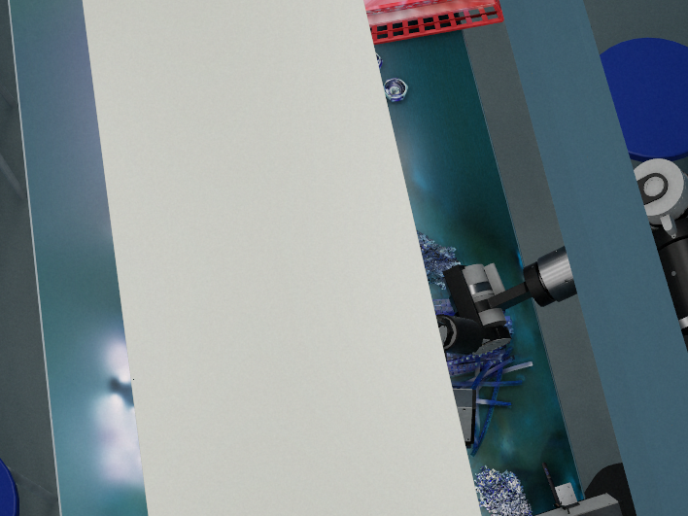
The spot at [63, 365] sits 2.73 m from the camera.
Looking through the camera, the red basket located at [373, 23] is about 2.98 m away.
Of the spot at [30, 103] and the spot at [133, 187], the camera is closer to the spot at [133, 187].
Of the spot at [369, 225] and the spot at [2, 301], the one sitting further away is the spot at [2, 301].
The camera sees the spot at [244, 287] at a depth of 2.06 m.
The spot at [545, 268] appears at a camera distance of 2.51 m.
